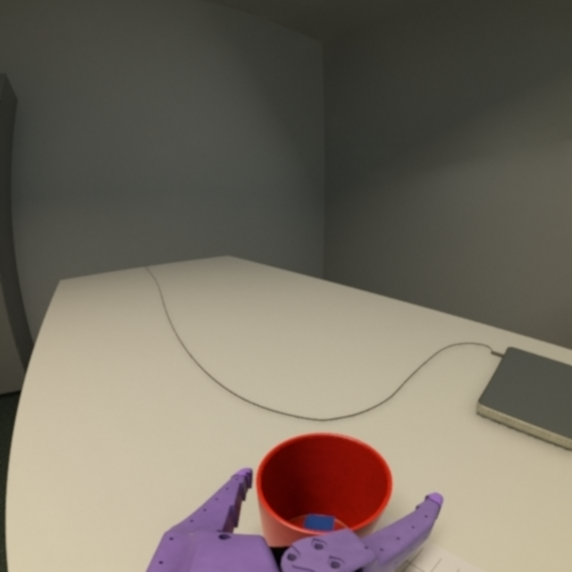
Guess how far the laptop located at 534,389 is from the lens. Depth: 26.8 centimeters.
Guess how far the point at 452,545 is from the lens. Depth: 12.7 centimeters.
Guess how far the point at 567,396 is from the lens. Depth: 23.4 centimeters.
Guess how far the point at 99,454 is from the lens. Depth: 21.3 centimeters.
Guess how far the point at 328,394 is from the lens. Depth: 33.9 centimeters.
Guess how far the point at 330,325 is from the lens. Depth: 55.4 centimeters.
